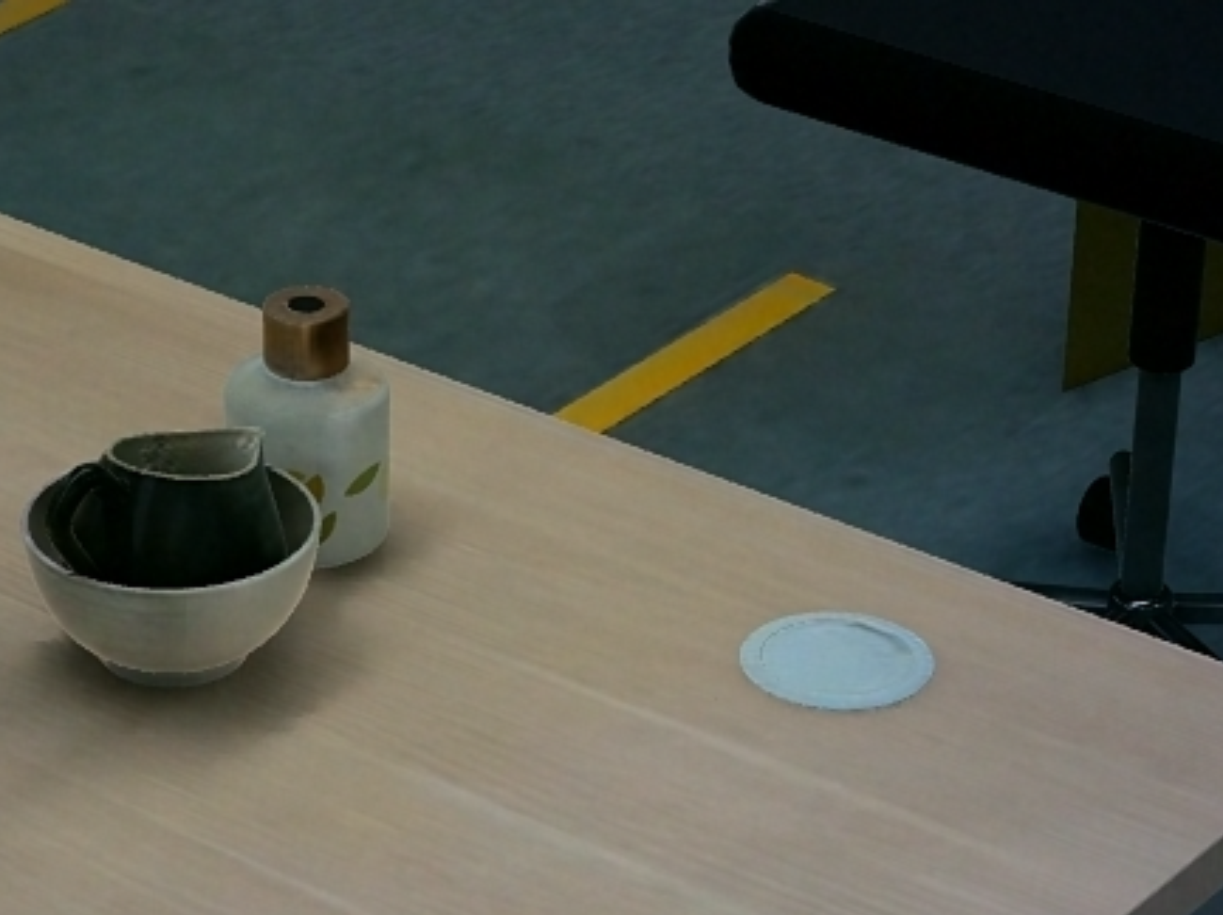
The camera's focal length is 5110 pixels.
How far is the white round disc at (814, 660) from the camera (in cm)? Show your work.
Physical size ≈ 7.7 cm
Opposite edges: (740, 660), (934, 660)
Size in pixels = 934 - 740 = 194 px
Depth = focal length · physical size / size in pixels = 5110 · 7.7 / 194 = 202.8 cm
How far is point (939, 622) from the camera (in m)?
2.049
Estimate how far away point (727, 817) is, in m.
1.920
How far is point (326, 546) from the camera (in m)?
2.073
